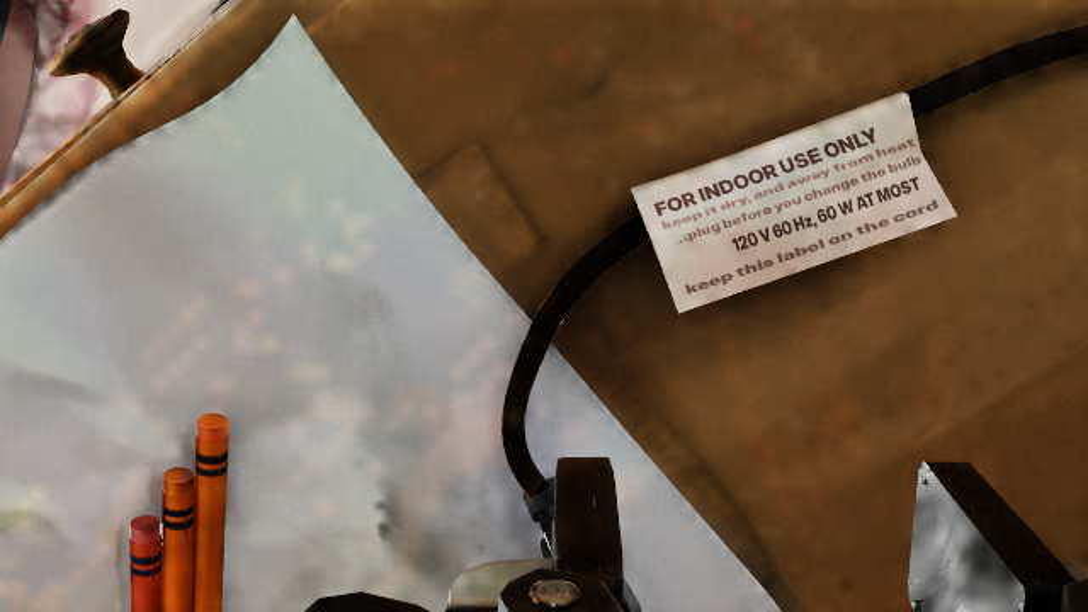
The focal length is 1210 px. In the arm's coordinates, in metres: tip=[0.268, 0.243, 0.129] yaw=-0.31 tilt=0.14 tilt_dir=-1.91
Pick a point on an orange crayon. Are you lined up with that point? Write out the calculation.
Orange crayon: at (209, 585)
Going straight down, the gripper lands at: (677, 264)
Offset right in the image ≈ -0.115 m
Offset up in the image ≈ -0.098 m
Image right, in the arm's axes = (cos(yaw), sin(yaw)) = (cos(-0.31), sin(-0.31)) = (0.952, -0.305)
Image up, in the arm's axes = (-sin(yaw), cos(yaw)) = (0.305, 0.952)
Move = offset right × image right + offset up × image up = -0.115 × (0.952, -0.305) + (-0.098) × (0.305, 0.952) = (-0.139, -0.058) m
Goal = tip + move = (0.268, 0.243) + (-0.139, -0.058) = (0.129, 0.185) m
Length of the move = √((-0.139)² + (-0.058)²) = 0.151 m
Lined up (within 0.02 m)? 0.151 ≥ 0.02, so no
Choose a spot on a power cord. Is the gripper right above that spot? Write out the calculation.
Power cord: at (733, 220)
Going straight down, the gripper lands at: (677, 264)
Offset right in the image ≈ 0.012 m
Offset up in the image ≈ 0.009 m
Image right, in the arm's axes = (cos(yaw), sin(yaw)) = (cos(-0.31), sin(-0.31)) = (0.952, -0.305)
Image up, in the arm's axes = (-sin(yaw), cos(yaw)) = (0.305, 0.952)
Move = offset right × image right + offset up × image up = 0.012 × (0.952, -0.305) + 0.009 × (0.305, 0.952) = (0.014, 0.005) m
Goal = tip + move = (0.268, 0.243) + (0.014, 0.005) = (0.282, 0.248) m
Length of the move = √(0.014² + 0.005²) = 0.015 m
Lined up (within 0.02 m)? 0.015 < 0.02, so yes
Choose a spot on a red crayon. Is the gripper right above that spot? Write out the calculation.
Red crayon: at (143, 572)
Going straight down, the gripper lands at: (677, 264)
Offset right in the image ≈ -0.131 m
Offset up in the image ≈ -0.093 m
Image right, in the arm's axes = (cos(yaw), sin(yaw)) = (cos(-0.31), sin(-0.31)) = (0.952, -0.305)
Image up, in the arm's axes = (-sin(yaw), cos(yaw)) = (0.305, 0.952)
Move = offset right × image right + offset up × image up = -0.131 × (0.952, -0.305) + (-0.093) × (0.305, 0.952) = (-0.153, -0.049) m
Goal = tip + move = (0.268, 0.243) + (-0.153, -0.049) = (0.115, 0.194) m
Length of the move = √((-0.153)² + (-0.049)²) = 0.161 m
Lined up (within 0.02 m)? 0.161 ≥ 0.02, so no
